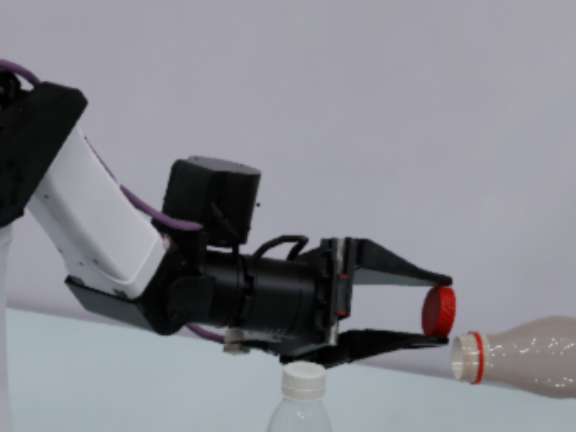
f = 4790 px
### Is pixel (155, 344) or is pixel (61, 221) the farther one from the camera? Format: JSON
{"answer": "pixel (155, 344)"}

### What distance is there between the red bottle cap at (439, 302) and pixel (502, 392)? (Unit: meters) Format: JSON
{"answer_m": 0.53}

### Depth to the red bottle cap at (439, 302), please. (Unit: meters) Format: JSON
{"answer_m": 3.58}

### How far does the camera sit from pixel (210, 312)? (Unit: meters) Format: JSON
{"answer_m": 3.55}

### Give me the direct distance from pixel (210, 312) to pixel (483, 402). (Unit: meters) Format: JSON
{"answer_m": 0.57}

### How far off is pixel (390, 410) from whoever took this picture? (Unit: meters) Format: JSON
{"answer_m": 4.04}

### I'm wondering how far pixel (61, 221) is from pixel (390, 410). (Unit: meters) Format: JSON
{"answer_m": 0.71}

